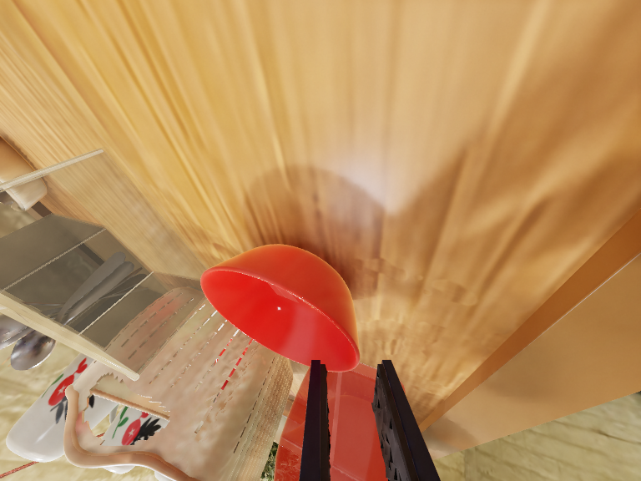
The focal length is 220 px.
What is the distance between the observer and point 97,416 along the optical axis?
252mm

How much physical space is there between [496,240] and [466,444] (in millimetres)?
245

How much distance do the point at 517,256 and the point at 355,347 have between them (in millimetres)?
67

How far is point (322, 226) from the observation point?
104 millimetres

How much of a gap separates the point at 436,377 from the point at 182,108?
0.223m

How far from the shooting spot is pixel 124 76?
9.1cm

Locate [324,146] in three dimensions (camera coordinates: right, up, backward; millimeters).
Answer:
(1, 33, -78)

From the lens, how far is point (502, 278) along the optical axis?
0.085m

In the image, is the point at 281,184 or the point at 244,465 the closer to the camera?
the point at 281,184

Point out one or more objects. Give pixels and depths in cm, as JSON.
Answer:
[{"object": "clear plastic box", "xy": [88, 279], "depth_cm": 12.2}, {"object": "clear container", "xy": [13, 313], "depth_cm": 10.1}, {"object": "small red bowl", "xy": [281, 320], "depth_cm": 14.7}]

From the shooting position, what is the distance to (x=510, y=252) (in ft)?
0.253

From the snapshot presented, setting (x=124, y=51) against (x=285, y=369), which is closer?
(x=124, y=51)

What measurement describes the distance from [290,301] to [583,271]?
0.134 metres

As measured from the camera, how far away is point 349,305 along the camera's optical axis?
9.8 centimetres

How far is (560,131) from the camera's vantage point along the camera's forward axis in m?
0.052

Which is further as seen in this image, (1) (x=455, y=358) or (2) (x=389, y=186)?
(1) (x=455, y=358)

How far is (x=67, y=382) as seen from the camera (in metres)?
0.244

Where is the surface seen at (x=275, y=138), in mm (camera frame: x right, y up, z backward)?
(-17, 39, -83)
